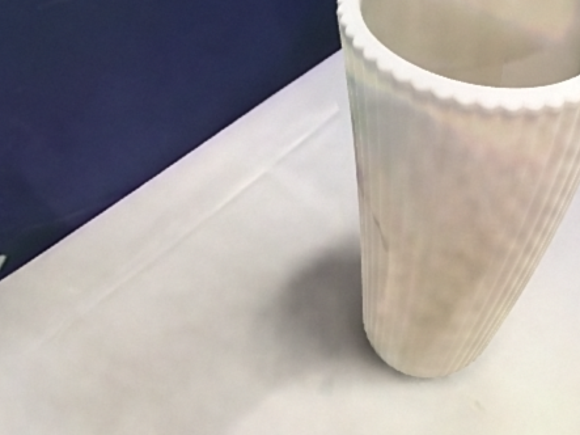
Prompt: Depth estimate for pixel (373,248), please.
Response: 6.7 in

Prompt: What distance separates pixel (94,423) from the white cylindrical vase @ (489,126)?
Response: 10.7 in

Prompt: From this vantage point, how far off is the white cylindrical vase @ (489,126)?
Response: 3.6 in

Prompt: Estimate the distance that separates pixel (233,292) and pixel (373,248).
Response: 5.9 in

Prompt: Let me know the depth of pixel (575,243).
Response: 10.9 in

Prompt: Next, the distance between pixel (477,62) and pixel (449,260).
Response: 2.8 in

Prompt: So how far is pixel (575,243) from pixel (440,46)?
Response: 7.6 in

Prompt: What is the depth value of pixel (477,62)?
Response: 6.3 in

